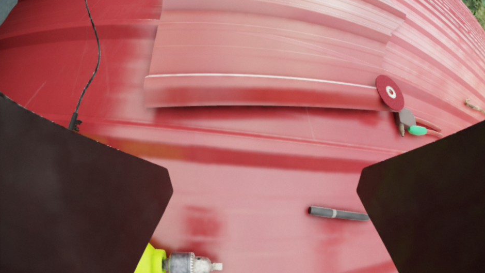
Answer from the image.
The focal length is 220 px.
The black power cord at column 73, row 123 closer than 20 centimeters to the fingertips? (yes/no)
no
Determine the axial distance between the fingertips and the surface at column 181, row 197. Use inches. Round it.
about 7 inches
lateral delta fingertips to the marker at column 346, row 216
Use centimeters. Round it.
right 16 centimeters
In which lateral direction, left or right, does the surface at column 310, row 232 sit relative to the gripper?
right
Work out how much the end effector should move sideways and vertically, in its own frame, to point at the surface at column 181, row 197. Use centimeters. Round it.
left 13 centimeters, down 18 centimeters
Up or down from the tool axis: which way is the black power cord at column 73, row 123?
down
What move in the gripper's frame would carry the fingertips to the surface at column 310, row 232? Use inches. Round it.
right 3 inches, down 10 inches, forward 7 inches
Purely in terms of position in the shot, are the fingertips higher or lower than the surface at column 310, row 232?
higher
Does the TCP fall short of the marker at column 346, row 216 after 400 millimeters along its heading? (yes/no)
no
